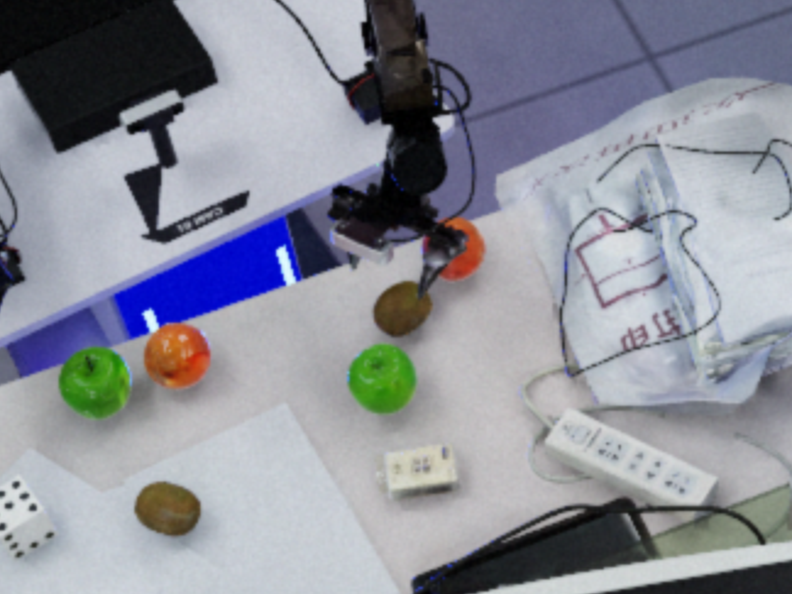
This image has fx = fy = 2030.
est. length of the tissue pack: 0.09 metres.
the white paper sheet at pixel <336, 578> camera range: 2.25 metres.
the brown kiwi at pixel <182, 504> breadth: 0.07 metres.
